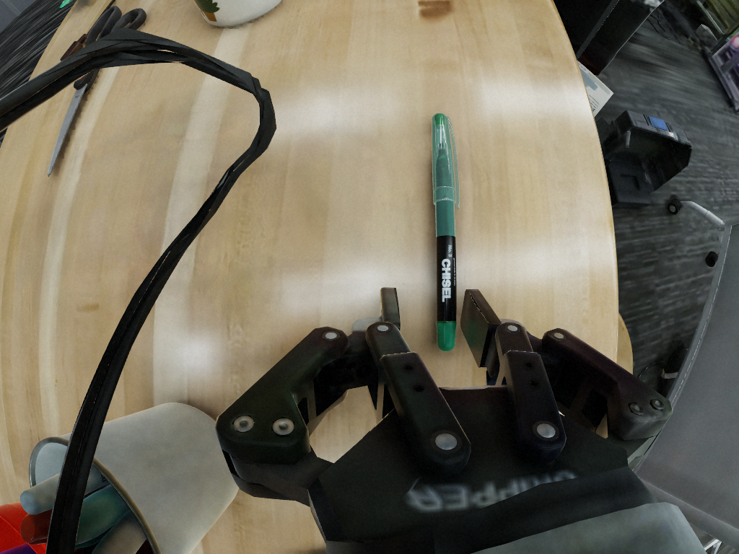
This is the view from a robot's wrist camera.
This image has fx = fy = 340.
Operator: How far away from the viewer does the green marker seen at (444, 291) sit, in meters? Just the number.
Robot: 0.167
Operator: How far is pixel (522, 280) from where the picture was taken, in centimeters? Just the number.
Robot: 17.7
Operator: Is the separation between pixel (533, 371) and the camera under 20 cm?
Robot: Yes
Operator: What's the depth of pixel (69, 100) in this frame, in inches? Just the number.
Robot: 8.2
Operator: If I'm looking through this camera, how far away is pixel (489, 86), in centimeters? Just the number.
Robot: 19.4
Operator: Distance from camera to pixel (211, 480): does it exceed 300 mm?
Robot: No
